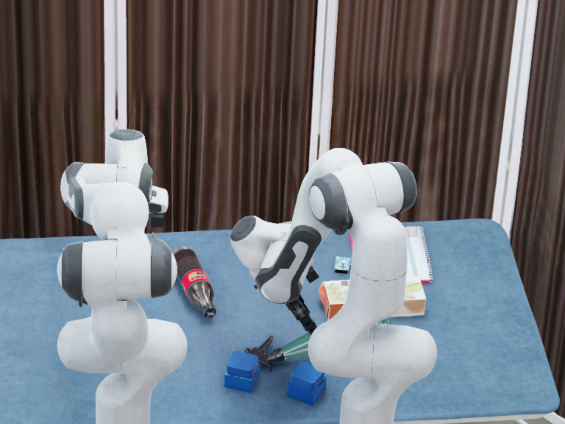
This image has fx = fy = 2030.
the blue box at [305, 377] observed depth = 4.44 m
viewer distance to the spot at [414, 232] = 4.99 m
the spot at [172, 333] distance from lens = 4.02 m
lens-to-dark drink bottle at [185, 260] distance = 4.78 m
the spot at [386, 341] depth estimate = 4.02 m
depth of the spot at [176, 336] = 4.01 m
